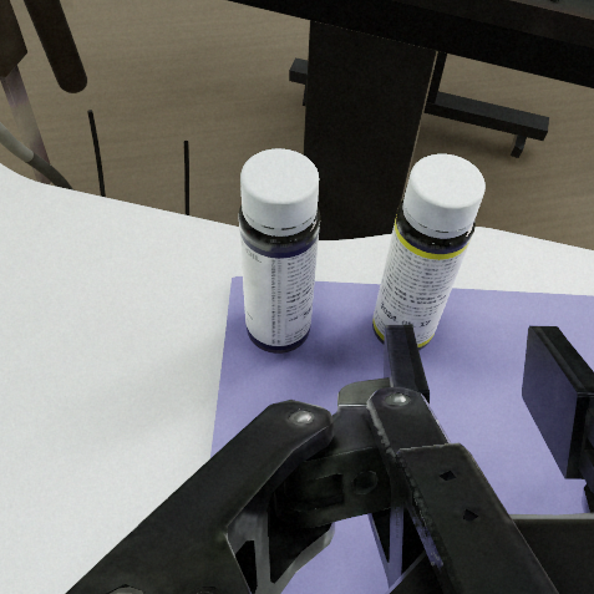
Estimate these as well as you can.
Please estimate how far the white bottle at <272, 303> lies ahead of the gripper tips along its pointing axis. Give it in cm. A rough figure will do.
about 4 centimeters
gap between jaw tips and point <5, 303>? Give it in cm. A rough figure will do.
about 17 centimeters
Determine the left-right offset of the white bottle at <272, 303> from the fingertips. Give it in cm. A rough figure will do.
6 centimeters to the left
